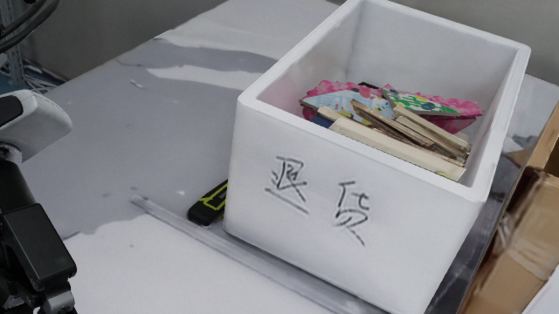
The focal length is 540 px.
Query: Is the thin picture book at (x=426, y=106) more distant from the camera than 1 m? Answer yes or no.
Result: no
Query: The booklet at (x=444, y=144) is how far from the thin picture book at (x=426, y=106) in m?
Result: It's about 0.106 m.
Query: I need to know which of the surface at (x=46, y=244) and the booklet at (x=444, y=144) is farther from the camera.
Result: Looks like the booklet at (x=444, y=144).
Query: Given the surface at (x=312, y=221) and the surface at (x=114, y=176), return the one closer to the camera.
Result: Pretty sure it's the surface at (x=312, y=221).
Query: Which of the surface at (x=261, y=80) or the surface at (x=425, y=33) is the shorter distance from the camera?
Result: That would be the surface at (x=261, y=80).
